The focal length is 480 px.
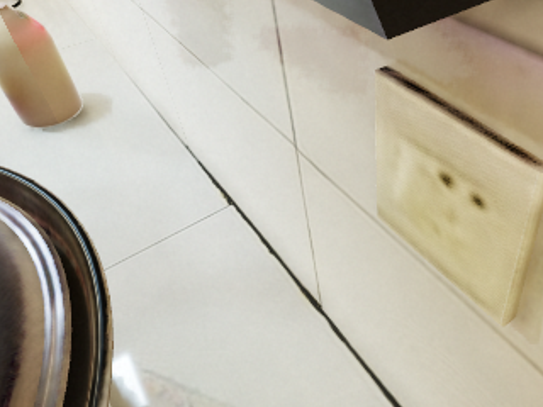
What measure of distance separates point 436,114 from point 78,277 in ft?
0.566

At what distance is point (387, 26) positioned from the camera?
0.088m

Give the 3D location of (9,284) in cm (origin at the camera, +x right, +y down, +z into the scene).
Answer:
(-10.0, 3.0, 21.8)

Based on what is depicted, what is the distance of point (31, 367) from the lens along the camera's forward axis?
19.5 cm

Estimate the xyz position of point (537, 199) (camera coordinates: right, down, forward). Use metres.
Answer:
(0.091, -0.001, 0.149)

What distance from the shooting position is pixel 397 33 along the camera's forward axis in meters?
0.091

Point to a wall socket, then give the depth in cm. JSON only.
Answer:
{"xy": [499, 192], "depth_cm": 16.2}

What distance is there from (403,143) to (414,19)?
11.4cm

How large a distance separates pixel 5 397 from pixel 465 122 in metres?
0.182

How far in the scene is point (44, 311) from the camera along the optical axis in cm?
21.5

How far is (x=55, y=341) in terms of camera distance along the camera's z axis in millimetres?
203

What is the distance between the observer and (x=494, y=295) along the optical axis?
194mm

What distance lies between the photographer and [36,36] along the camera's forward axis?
2.271ft

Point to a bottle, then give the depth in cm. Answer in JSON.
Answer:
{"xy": [38, 75], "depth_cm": 71.8}

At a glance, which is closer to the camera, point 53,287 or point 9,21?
point 53,287

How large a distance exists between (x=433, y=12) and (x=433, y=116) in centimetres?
8.8

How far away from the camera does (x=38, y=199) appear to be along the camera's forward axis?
269mm
